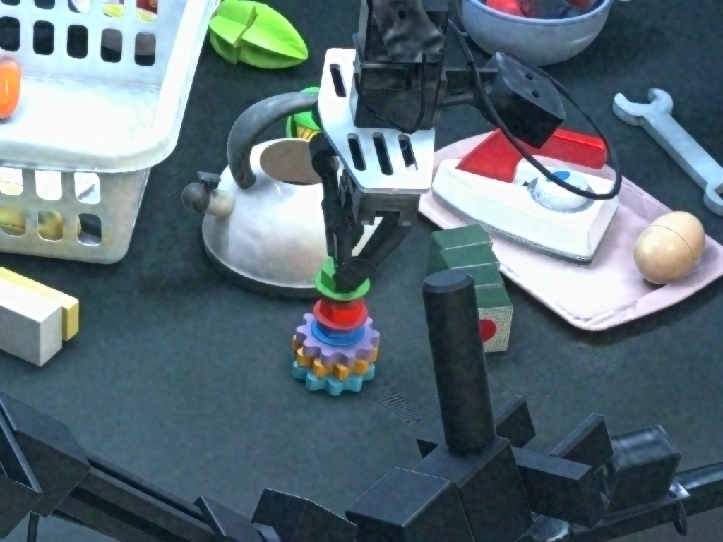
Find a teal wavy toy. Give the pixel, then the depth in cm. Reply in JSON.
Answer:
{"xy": [337, 385], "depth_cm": 151.9}

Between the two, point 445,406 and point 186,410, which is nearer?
point 445,406

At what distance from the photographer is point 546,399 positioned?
153.9cm

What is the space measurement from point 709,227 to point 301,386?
35.0 cm

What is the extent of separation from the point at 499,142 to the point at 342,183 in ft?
0.86

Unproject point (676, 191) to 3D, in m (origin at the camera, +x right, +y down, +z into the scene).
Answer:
(0.226, -0.057, 1.742)

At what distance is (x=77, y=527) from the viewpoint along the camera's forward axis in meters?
1.41

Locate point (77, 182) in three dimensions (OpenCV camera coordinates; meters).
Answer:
(-0.196, -0.061, 1.674)

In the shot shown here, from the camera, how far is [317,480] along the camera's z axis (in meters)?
1.46

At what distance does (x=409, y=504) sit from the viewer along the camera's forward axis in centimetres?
106.6

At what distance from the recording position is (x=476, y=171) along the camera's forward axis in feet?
5.52

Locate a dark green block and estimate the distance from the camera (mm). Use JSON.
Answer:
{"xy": [437, 237], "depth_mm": 1609}

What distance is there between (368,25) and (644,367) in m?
0.33

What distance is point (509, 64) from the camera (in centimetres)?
144.2

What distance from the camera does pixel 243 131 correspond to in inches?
61.67

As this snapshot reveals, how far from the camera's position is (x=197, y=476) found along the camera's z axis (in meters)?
1.46

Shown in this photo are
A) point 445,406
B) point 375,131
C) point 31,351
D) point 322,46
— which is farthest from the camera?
point 322,46

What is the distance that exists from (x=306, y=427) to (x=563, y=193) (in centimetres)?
27.7

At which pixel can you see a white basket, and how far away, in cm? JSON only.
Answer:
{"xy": [122, 123], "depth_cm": 174.7}

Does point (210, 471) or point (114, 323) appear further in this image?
point (114, 323)
